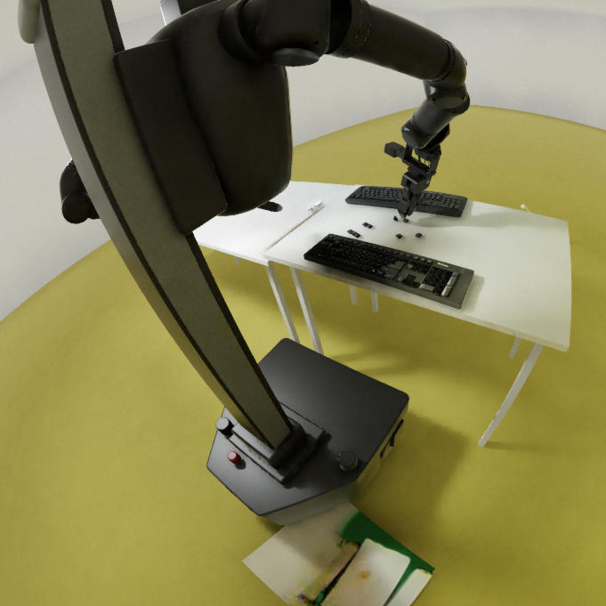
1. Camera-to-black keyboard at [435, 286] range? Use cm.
The depth is 67.6cm.
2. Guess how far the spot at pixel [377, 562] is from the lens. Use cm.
About 75.9cm from the camera.
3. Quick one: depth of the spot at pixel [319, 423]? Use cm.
94.9cm, roughly.
